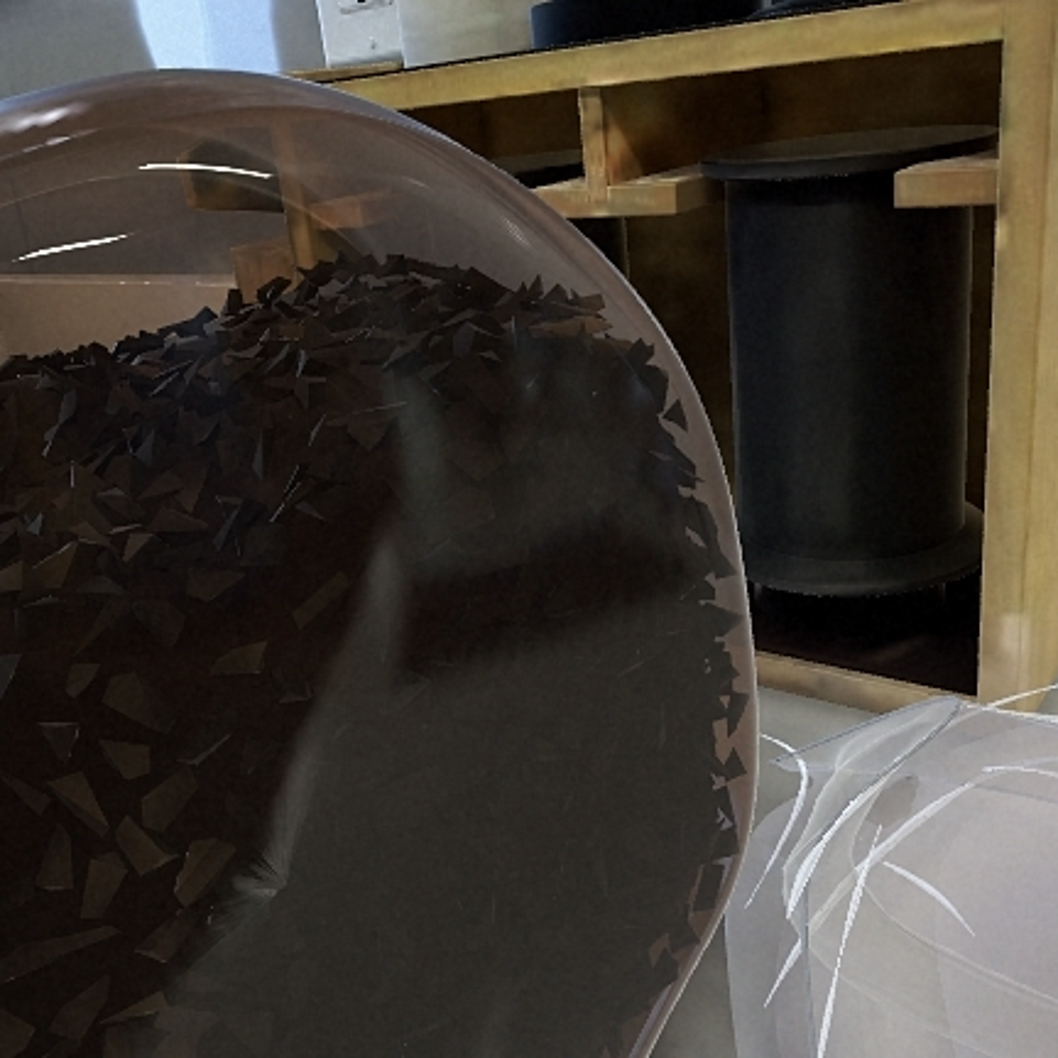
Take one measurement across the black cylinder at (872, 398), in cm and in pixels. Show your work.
Real size ≈ 15.2 cm
Edges: (846, 132), (896, 631)
Size in the image = √((896 − 846)² + (631 − 132)²) = 501 px
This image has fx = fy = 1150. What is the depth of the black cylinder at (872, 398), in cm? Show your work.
Distance = focal length × real size ÷ size in the image = 1150 × 15.2 ÷ 501 = 34.9 cm
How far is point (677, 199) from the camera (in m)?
0.331
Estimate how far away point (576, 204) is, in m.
0.351
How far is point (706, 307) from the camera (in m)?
0.456
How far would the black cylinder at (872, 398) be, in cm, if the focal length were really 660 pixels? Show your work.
Distance = focal length × real size ÷ size in the image = 660 × 15.2 ÷ 501 = 20.0 cm
